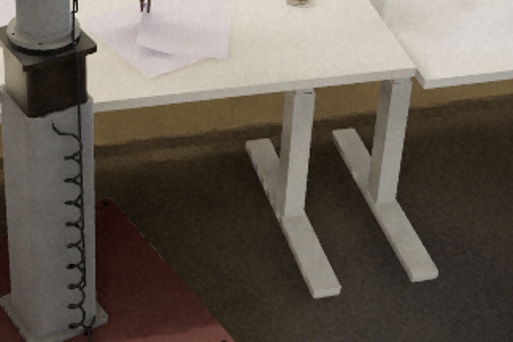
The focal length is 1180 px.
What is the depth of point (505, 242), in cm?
335.5
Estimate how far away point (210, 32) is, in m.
2.789
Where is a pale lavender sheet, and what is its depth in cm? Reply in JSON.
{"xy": [188, 16], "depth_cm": 284.6}
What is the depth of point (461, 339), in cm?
301.3
